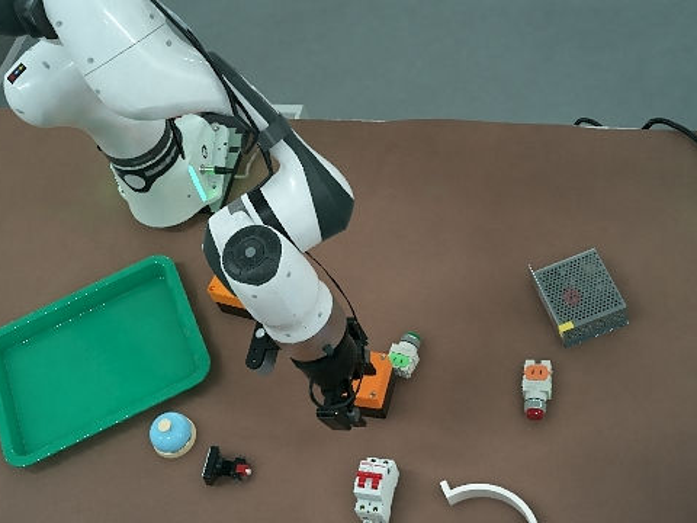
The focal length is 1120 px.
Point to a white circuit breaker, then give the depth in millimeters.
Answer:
(371, 509), 1467 millimeters

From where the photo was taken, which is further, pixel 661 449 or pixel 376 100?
pixel 376 100

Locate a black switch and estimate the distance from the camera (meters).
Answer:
[217,461], 1.577 meters

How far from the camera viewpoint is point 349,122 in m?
1.913

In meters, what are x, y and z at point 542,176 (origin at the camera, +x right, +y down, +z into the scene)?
(0.304, -0.133, 1.752)

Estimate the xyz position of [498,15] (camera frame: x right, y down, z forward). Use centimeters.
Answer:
(40.8, -66.8, 303.6)

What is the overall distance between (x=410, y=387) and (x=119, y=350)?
0.474 meters

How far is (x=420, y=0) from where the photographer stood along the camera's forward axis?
3140 mm

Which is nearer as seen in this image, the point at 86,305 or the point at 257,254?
the point at 257,254

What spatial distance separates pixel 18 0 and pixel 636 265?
3.023 feet

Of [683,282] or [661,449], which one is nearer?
[661,449]

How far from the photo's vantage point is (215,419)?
1.650 meters

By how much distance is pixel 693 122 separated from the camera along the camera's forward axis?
8.801 ft

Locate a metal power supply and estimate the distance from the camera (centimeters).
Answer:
(568, 301), 157.2 centimeters

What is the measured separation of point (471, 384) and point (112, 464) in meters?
0.539

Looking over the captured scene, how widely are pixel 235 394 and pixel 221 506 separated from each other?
174 mm

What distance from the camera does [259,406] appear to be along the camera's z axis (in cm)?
164.5

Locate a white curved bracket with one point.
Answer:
[490, 490]

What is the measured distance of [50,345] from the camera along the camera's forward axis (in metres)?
1.796

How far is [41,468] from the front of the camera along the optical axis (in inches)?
65.95

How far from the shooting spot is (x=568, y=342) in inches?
61.93

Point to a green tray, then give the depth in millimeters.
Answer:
(105, 378), 1734 millimeters
